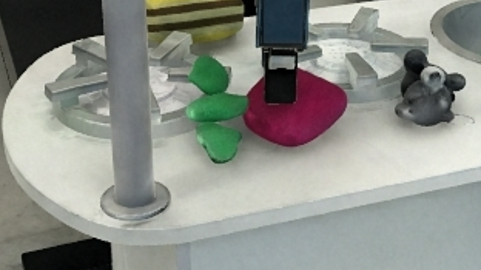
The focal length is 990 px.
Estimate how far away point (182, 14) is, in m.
0.833
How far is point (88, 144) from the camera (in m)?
0.702
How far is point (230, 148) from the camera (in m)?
0.688
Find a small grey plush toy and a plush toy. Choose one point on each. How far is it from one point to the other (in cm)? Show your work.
Small grey plush toy: pixel (426, 81), depth ≈ 73.7 cm
Plush toy: pixel (295, 124), depth ≈ 69.6 cm
Offset in the image plane ≈ 9.9 cm
Depth offset = 73.7 - 69.6 = 4.1 cm
Distance = √(offset in the image plane² + depth offset²) = √(9.9² + 4.1²) = 10.7 cm
